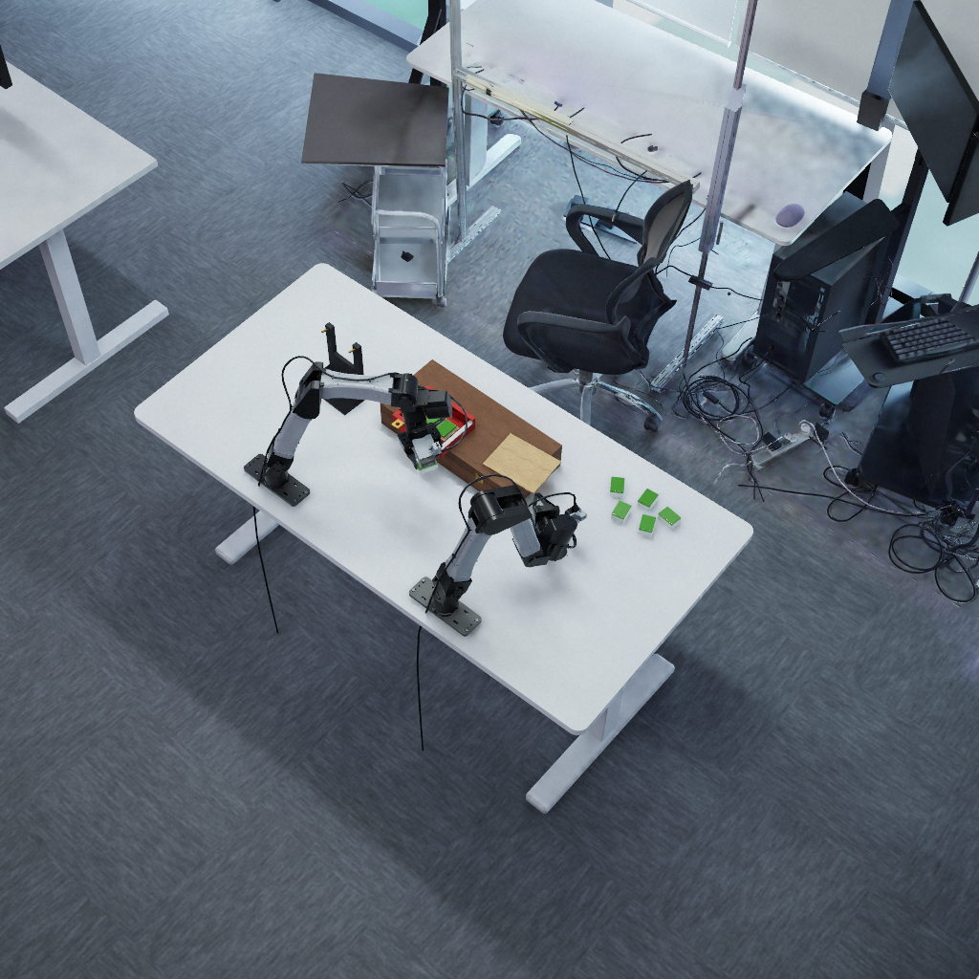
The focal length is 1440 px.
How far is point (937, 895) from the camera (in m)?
4.046
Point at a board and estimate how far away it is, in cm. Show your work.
Position in the image: (534, 466)
Edges: (496, 448), (547, 478)
Size in pixels = sqrt((547 - 496)^2 + (478 - 448)^2) = 59 px
Real size: about 16.9 cm
Depth = focal length * real size / size in pixels = 1440 * 16.9 / 59 = 412.5 cm
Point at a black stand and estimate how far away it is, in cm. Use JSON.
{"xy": [337, 362], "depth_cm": 413.2}
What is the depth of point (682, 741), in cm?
432.3
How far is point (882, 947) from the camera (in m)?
3.954
